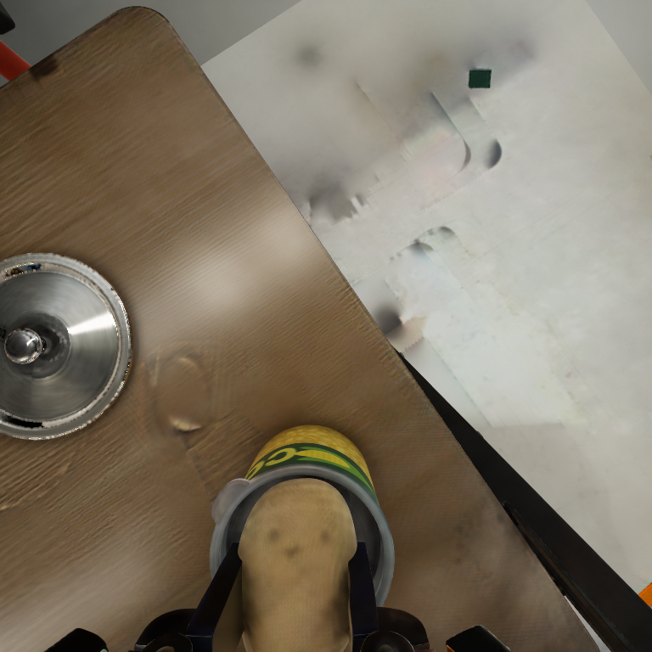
Operator: How far is the spot at x=254, y=345 from me, looking through this camera? No need to be exact. Spell it out.
Robot: Eighteen centimetres.
Operator: Estimate the distance that separates the spot at x=371, y=604 and the spot at x=143, y=488. No need to be exact. Spell it out.
Robot: Fourteen centimetres.
Operator: Can you tell how far the spot at x=143, y=488 is from the camera? No need to be exact. Spell it out.
Robot: Eighteen centimetres.
Operator: Distance of the spot at x=202, y=100 from the lens? No need to be exact. Spell it out.
Robot: Eighteen centimetres.
Operator: Distance of the spot at x=265, y=213 from the lens? No need to be exact. Spell it out.
Robot: Eighteen centimetres.
Operator: Compute the norm of the vector from the spot at x=265, y=213 to the spot at x=254, y=345. No need to be exact. Spell it out.
Robot: Seven centimetres.
Operator: Camera distance of the spot at x=448, y=584? No need to be exact. Spell it out.
Robot: Seventeen centimetres.
